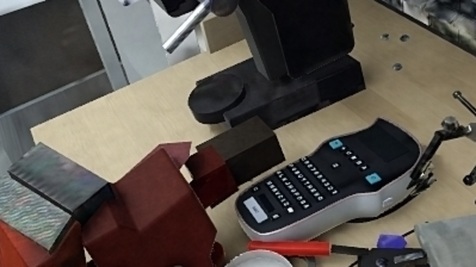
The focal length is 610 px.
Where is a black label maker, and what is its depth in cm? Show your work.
Pixel: (347, 180)
Opposite edges: (241, 226), (422, 147)
Apparent size = sqrt((422 - 241)^2 + (226 - 147)^2) = 197 px
True size ≈ 20.8 cm
Distance from the camera = focal length * true size / apparent size = 610 * 20.8 / 197 = 64.4 cm
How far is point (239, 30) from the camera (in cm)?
100.8
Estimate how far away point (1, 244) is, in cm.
58.6
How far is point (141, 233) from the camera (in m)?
0.562
